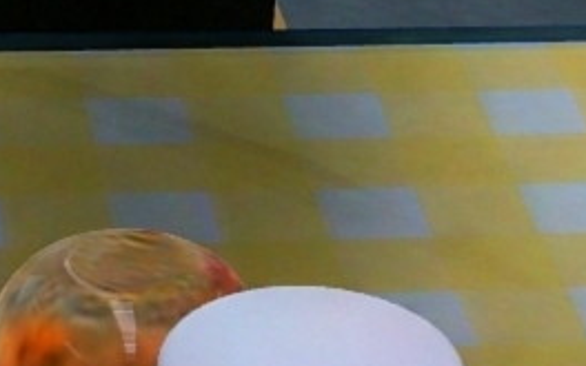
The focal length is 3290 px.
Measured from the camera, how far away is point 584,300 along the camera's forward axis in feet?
2.691

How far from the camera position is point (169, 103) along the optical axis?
2.970 feet

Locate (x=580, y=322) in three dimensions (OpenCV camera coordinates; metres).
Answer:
(0.071, 0.034, 0.810)

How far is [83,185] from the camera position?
0.859 meters

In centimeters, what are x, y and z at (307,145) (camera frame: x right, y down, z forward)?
(0.4, -1.0, 88.7)

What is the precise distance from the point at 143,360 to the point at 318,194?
0.180 meters

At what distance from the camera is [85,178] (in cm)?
86.3

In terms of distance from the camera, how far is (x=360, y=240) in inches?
33.13

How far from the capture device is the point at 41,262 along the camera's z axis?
2.332 feet

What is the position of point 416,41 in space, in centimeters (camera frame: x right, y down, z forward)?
(3.6, -4.1, 95.3)

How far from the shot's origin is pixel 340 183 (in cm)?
86.9

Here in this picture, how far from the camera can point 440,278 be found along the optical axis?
0.826m

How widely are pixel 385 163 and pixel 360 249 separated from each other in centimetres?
5.0

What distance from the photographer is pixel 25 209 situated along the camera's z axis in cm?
84.6
